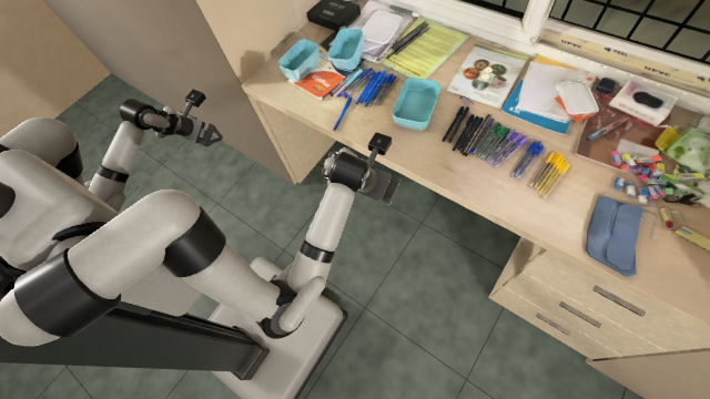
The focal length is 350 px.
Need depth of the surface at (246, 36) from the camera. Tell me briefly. The surface at (246, 36) sits 1186 millimetres from the camera.
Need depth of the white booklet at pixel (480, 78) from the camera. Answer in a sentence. The white booklet at pixel (480, 78) sits 1152 millimetres from the camera.
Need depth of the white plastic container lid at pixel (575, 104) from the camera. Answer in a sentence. The white plastic container lid at pixel (575, 104) sits 1052 millimetres from the camera.
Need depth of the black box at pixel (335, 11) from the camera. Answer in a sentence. The black box at pixel (335, 11) sits 1337 millimetres from the camera.
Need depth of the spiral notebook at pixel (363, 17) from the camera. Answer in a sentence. The spiral notebook at pixel (363, 17) sits 1358 millimetres from the camera.
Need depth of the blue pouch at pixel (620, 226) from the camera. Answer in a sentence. The blue pouch at pixel (620, 226) sits 857 millimetres from the camera.
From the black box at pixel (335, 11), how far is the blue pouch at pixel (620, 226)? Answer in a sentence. Measured point to point, the black box at pixel (335, 11) and the blue pouch at pixel (620, 226) are 1181 millimetres apart.
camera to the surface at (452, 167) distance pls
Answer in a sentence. The photo places the surface at (452, 167) at a depth of 1012 millimetres.
